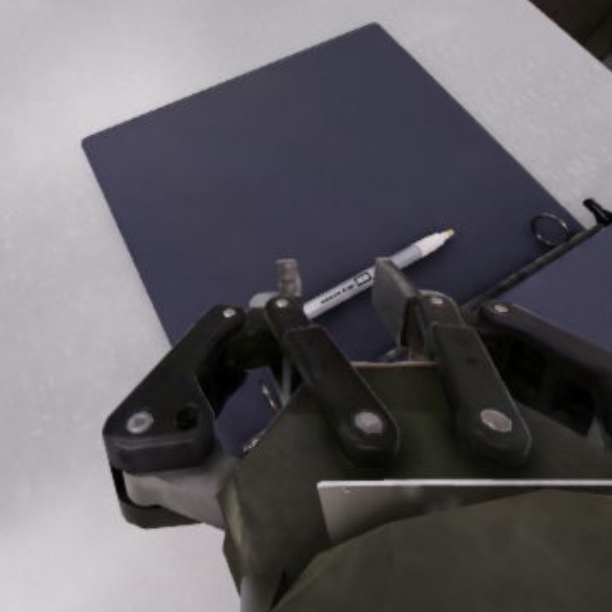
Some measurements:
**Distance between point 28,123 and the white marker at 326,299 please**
They're about 279 millimeters apart.

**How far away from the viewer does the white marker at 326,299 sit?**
Approximately 229 millimeters.

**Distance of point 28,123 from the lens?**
That's 239 millimeters.

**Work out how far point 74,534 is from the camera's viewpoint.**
It's about 195 millimeters away.

